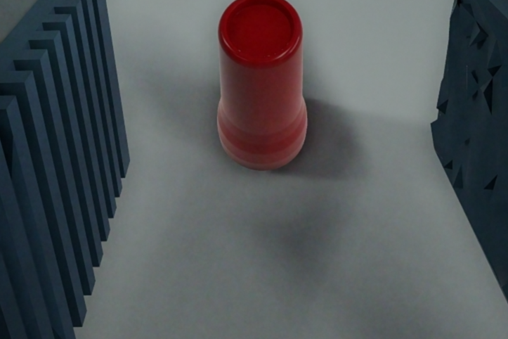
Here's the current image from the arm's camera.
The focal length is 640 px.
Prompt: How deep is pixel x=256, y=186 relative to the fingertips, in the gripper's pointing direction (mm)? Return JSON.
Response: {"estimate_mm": 15}

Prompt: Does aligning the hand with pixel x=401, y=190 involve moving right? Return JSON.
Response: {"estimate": true}

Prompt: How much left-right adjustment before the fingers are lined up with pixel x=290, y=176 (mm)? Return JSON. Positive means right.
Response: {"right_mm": 3}

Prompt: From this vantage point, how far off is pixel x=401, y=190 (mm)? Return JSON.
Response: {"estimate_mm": 102}

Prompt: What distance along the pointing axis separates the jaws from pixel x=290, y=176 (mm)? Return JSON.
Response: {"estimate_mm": 16}

